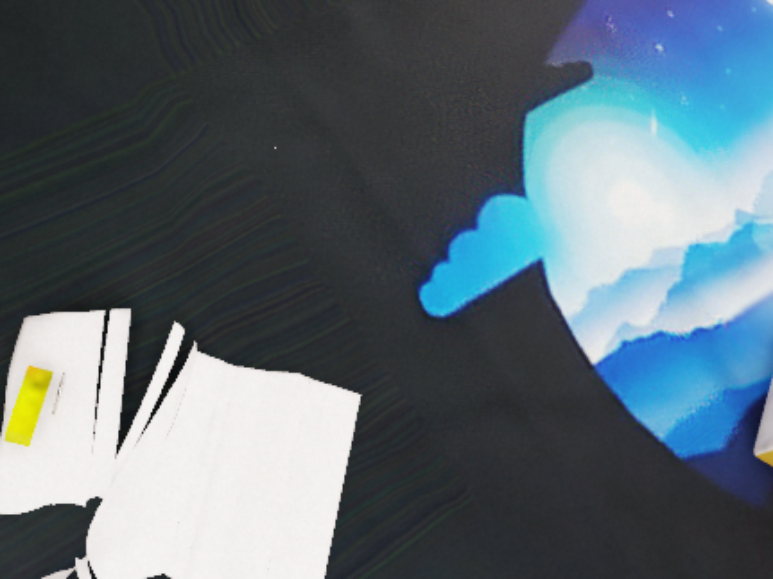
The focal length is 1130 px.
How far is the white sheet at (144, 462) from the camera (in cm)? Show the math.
True size: about 16.0 cm
Edge pixels: (0, 444), (342, 488)
Size in the image = sqrt((342 - 0)^2 + (488 - 444)^2) = 345 px
Depth = focal length * true size / size in the image = 1130 * 16.0 / 345 = 52.4 cm
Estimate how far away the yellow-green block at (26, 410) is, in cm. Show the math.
True size: about 3.5 cm
Edge pixels: (16, 443), (41, 368)
Size in the image = sqrt((41 - 16)^2 + (443 - 368)^2) = 79 px
Depth = focal length * true size / size in the image = 1130 * 3.5 / 79 = 50.1 cm
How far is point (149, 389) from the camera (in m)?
0.512
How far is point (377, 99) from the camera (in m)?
0.617
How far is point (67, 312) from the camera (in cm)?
51.7
